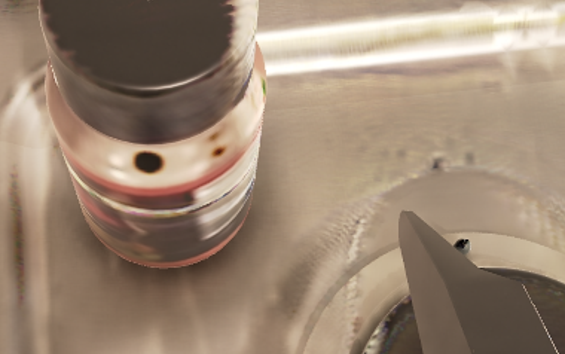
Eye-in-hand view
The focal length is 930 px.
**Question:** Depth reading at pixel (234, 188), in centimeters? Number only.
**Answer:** 22.6

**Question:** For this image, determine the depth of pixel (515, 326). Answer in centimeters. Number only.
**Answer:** 14.1

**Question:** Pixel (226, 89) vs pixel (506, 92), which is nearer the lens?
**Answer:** pixel (226, 89)

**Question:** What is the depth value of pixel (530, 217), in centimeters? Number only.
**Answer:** 27.4

